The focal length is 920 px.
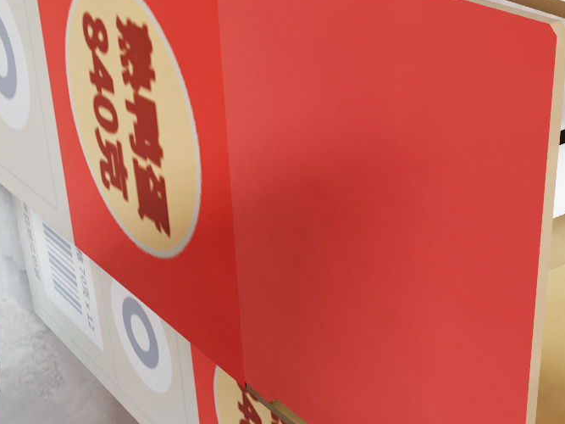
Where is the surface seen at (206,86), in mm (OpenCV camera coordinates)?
(-12, -20, 149)

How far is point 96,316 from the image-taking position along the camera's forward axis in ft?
1.048

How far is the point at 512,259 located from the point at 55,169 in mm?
147

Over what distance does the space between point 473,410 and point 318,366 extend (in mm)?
35

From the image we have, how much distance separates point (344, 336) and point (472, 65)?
51 millimetres

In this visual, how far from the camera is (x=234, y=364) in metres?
0.169

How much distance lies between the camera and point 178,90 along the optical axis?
0.157m

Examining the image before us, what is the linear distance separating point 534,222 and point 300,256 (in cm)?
4.9

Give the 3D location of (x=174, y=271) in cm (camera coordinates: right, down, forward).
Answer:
(-2.1, 1.2, 18.0)

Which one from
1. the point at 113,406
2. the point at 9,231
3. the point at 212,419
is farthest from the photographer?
the point at 113,406

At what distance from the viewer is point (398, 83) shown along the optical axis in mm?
108

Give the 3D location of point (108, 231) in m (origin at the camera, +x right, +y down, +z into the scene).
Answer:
(-0.039, 0.004, 0.204)

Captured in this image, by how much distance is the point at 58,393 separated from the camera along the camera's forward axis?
16.06 inches

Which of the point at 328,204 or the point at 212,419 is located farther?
the point at 212,419

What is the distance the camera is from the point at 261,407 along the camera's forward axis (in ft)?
0.759

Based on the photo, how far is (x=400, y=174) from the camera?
112 millimetres

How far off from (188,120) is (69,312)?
0.205 metres

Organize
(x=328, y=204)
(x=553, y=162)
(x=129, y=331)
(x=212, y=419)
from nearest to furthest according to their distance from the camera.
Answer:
(x=553, y=162) < (x=328, y=204) < (x=212, y=419) < (x=129, y=331)

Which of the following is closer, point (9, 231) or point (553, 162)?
point (553, 162)

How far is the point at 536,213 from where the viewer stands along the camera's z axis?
0.094m

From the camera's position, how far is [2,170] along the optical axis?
0.260m

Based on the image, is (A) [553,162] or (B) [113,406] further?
(B) [113,406]

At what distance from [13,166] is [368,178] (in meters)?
0.157
